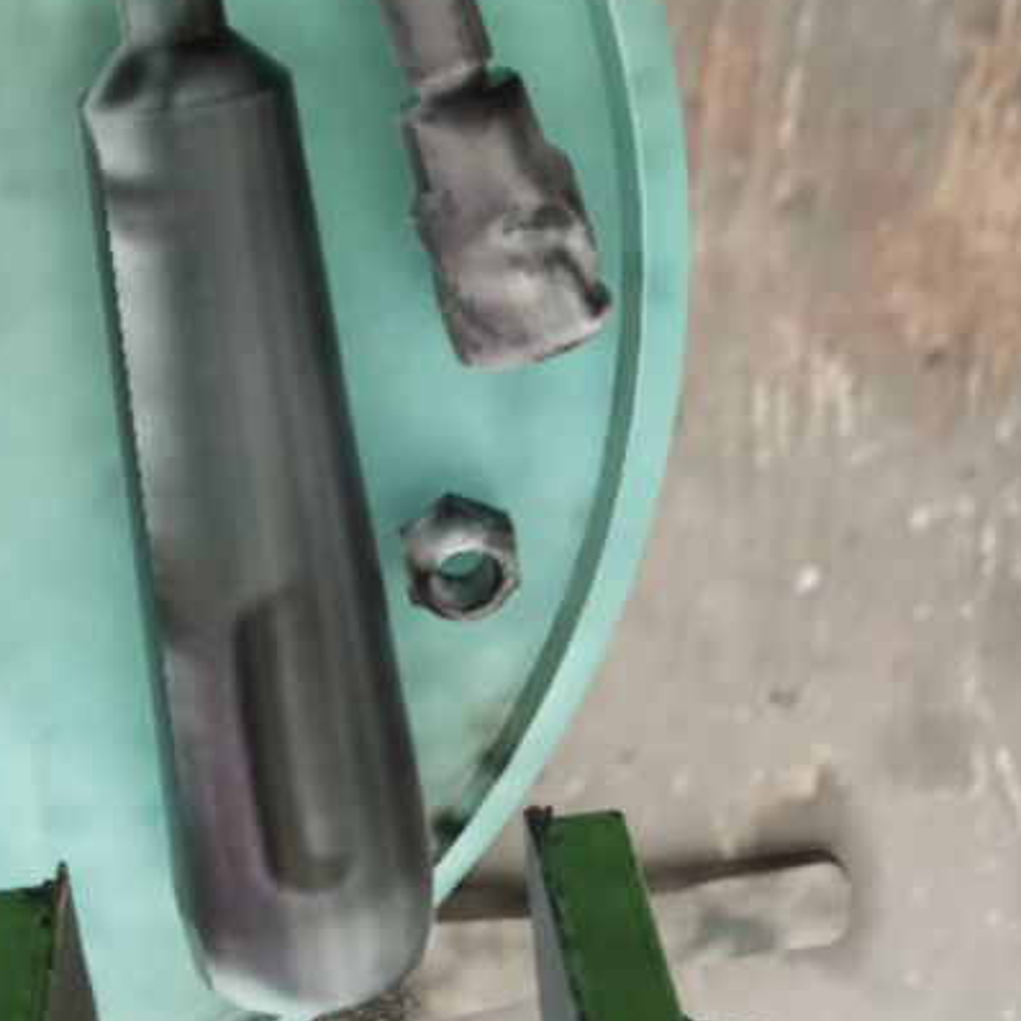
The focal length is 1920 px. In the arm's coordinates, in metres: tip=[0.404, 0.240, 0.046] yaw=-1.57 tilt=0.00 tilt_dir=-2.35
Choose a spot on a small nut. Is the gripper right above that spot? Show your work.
Small nut: pixel (455, 599)
Spot straight below the gripper: (310, 923)
Gap right in the image ~ 0.016 m
Gap up in the image ~ 0.021 m
Image right, in the arm's axes = (cos(yaw), sin(yaw)) = (cos(-1.57), sin(-1.57)) = (0.001, -1.000)
Image up, in the arm's axes = (-sin(yaw), cos(yaw)) = (1.000, 0.001)
Move = gap right * image right + gap up * image up = 0.016 * (0.001, -1.000) + 0.021 * (1.000, 0.001) = (0.021, -0.016) m
New position = tip + move = (0.404, 0.240) + (0.021, -0.016) = (0.425, 0.224) m
Length of the move = sqrt(0.021**2 + (-0.016)**2) = 0.026 m
Lined up (within 0.02 m)? 0.026 >= 0.02, so no
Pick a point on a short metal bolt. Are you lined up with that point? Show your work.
Short metal bolt: pixel (483, 129)
Spot straight below the gripper: (310, 923)
Gap right in the image ~ 0.021 m
Gap up in the image ~ 0.064 m
Image right, in the arm's axes = (cos(yaw), sin(yaw)) = (cos(-1.57), sin(-1.57)) = (0.001, -1.000)
Image up, in the arm's axes = (-sin(yaw), cos(yaw)) = (1.000, 0.001)
Move = gap right * image right + gap up * image up = 0.021 * (0.001, -1.000) + 0.064 * (1.000, 0.001) = (0.064, -0.021) m
New position = tip + move = (0.404, 0.240) + (0.064, -0.021) = (0.468, 0.219) m
Length of the move = sqrt(0.064**2 + (-0.021)**2) = 0.067 m
Lined up (within 0.02 m)? 0.067 >= 0.02, so no
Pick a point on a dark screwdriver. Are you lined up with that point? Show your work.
Dark screwdriver: pixel (185, 114)
Spot straight below the gripper: (310, 923)
Gap right in the image ~ -0.001 m
Gap up in the image ~ 0.069 m
Image right, in the arm's axes = (cos(yaw), sin(yaw)) = (cos(-1.57), sin(-1.57)) = (0.001, -1.000)
Image up, in the arm's axes = (-sin(yaw), cos(yaw)) = (1.000, 0.001)
Move = gap right * image right + gap up * image up = -0.001 * (0.001, -1.000) + 0.069 * (1.000, 0.001) = (0.069, 0.001) m
New position = tip + move = (0.404, 0.240) + (0.069, 0.001) = (0.473, 0.241) m
Length of the move = sqrt(0.069**2 + 0.001**2) = 0.069 m
Lined up (within 0.02 m)? 0.069 >= 0.02, so no
